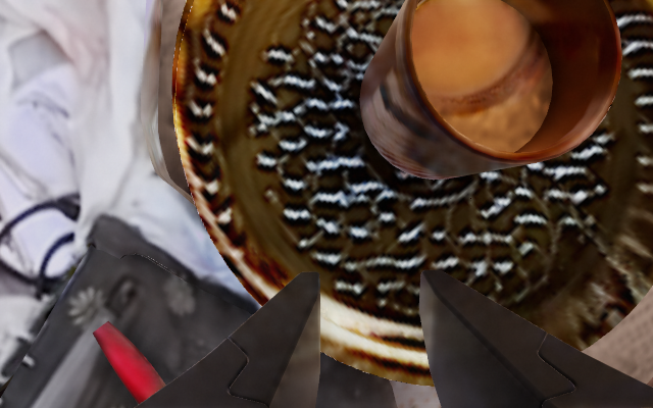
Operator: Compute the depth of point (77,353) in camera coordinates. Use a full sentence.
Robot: Relative to the camera, point (77,353) sits at a depth of 7.1 in.
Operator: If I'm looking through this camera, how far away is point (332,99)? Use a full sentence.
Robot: Point (332,99) appears at a camera distance of 7.6 in.
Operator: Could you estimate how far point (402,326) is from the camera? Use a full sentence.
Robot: As far as I can tell, point (402,326) is 7.2 in from the camera.
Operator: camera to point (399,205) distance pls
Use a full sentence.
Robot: From where the picture was taken, point (399,205) is about 7.6 in away.
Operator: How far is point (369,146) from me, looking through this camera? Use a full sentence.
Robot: The distance between the lens and point (369,146) is 7.6 in.
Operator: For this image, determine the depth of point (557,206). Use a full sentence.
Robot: In camera coordinates, point (557,206) has a depth of 7.9 in.
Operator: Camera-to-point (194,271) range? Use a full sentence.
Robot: In this image, the depth of point (194,271) is roughly 7.2 in.
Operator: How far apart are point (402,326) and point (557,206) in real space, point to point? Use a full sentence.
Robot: Point (557,206) lies at a distance from point (402,326) of about 3.1 in.
